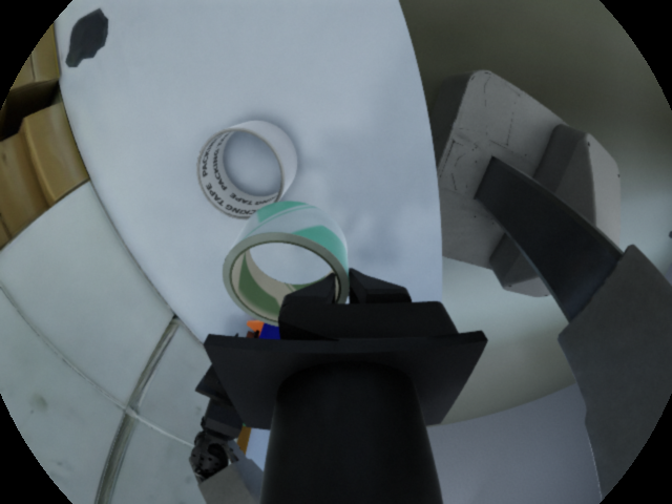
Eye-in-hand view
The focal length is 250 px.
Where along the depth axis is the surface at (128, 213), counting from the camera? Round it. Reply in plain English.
27 cm from the camera.
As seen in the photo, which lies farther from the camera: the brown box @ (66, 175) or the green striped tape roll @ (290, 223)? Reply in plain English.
Looks like the brown box.
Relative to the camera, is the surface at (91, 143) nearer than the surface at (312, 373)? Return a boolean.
False
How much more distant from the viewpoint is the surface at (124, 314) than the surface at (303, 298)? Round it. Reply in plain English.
Depth difference is 18 cm.
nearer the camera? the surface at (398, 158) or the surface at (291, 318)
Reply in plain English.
The surface at (291, 318) is nearer.
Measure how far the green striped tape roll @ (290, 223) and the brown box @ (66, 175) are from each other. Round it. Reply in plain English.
Approximately 37 cm.
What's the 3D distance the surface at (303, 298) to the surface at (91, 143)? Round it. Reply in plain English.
They're about 39 cm apart.
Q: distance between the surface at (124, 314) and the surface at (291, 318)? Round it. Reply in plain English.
It's about 38 cm.
